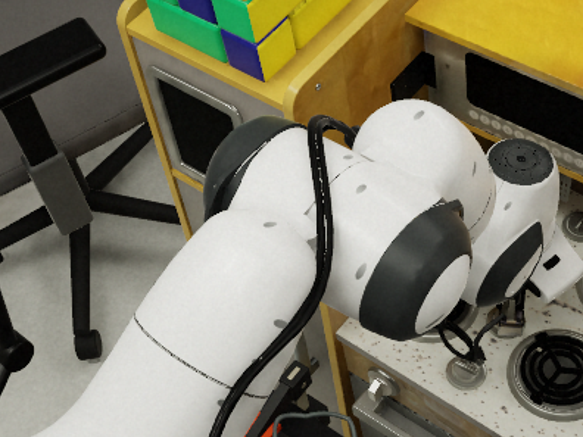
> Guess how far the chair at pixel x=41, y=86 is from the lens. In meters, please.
1.66 meters
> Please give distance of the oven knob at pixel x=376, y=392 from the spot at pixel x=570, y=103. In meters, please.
0.49 meters
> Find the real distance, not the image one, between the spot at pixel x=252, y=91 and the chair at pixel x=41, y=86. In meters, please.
0.56 meters
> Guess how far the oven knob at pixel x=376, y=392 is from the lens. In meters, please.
1.50 meters
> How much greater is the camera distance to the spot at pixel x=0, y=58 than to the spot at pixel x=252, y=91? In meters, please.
0.48 meters
